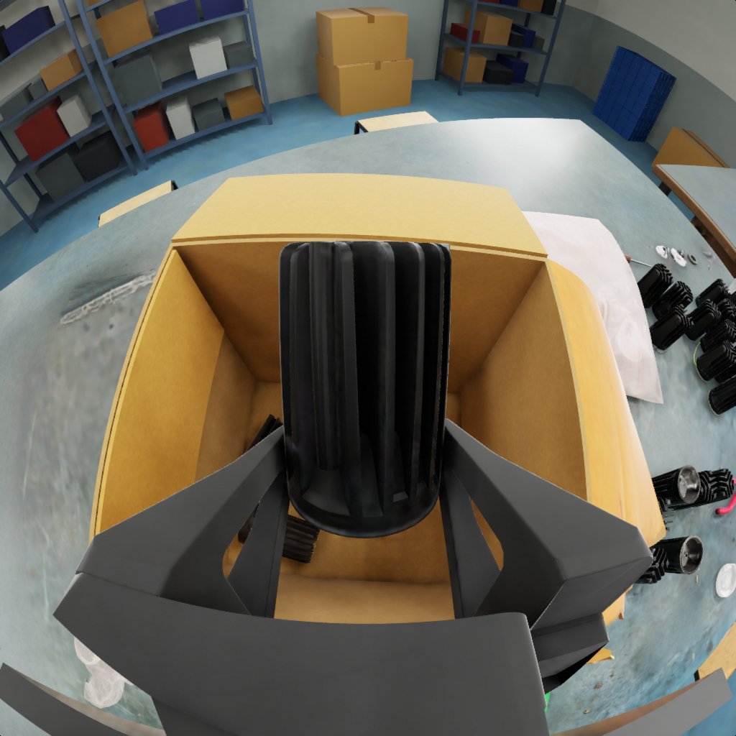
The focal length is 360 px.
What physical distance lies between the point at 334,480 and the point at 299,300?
0.046 meters

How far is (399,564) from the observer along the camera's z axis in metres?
0.344

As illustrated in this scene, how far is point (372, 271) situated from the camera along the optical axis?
73 mm

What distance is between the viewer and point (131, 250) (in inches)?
21.34

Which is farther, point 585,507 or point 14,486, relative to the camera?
point 14,486

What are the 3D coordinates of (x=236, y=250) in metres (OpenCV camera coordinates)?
(-0.087, -0.077, 0.216)

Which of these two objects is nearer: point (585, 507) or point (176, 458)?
point (585, 507)

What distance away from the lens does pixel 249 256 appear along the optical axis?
0.222m

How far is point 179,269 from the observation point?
216 millimetres

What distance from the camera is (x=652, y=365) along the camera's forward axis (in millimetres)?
412

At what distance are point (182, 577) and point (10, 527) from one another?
2.145 ft

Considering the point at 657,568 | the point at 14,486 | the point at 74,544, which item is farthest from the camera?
the point at 14,486

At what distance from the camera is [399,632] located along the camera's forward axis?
0.036 metres

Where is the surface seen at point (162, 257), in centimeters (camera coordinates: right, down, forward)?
(-35.7, -19.1, 53.0)

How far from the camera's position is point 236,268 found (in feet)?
0.765

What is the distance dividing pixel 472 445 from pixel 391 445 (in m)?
0.022

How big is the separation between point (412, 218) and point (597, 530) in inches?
8.69
